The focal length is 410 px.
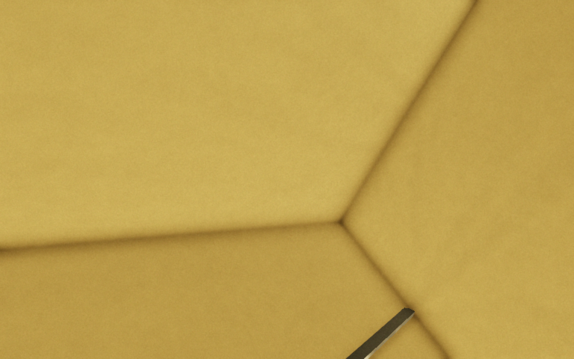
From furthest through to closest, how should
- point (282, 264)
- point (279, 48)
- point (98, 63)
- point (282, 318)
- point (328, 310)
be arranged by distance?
point (282, 264), point (328, 310), point (282, 318), point (279, 48), point (98, 63)

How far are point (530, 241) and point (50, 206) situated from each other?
290 mm

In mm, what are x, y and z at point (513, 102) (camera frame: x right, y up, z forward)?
(147, 50, 267)

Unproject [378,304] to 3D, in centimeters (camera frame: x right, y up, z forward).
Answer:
(7.2, -9.8, 32.2)

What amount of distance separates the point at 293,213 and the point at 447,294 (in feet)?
0.44

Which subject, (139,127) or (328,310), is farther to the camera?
(328,310)

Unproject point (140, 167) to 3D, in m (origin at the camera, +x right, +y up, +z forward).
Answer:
(-0.087, 0.007, 0.245)

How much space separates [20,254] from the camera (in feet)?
0.78

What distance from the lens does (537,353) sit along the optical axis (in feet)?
0.84

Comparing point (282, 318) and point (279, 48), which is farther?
point (282, 318)

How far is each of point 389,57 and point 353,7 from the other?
55mm

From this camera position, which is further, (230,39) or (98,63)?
(230,39)

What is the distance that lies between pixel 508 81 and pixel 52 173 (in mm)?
283

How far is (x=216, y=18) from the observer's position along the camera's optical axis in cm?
20.8

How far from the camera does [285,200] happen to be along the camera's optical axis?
0.33 meters

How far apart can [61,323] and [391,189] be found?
254mm

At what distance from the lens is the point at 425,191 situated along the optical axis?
1.048 feet

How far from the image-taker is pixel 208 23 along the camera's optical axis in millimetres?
208

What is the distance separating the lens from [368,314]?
30.8 cm

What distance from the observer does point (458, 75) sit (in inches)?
11.72

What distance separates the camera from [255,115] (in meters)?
0.26

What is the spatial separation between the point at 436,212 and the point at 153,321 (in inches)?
8.38

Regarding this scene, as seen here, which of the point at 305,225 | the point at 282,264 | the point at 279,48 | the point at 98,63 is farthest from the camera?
the point at 305,225
